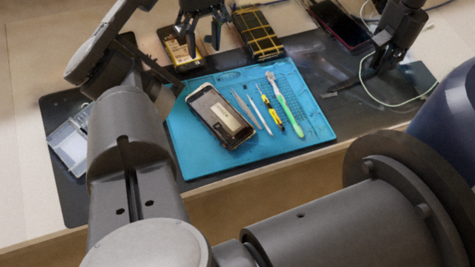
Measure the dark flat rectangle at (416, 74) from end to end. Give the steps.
Actual span ≈ 8.3 cm
Opposite edges: (408, 63), (428, 90)
Apparent span = √((428 - 408)² + (90 - 63)²) = 34 px
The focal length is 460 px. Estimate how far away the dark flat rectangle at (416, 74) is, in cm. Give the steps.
Depth = focal length · actual span / apparent span = 460 · 8.3 / 34 = 112.3 cm
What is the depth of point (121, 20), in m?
0.610
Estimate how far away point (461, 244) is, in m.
0.323
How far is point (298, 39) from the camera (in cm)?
114.7
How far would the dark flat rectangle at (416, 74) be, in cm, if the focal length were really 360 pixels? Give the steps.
Depth = focal length · actual span / apparent span = 360 · 8.3 / 34 = 87.9 cm
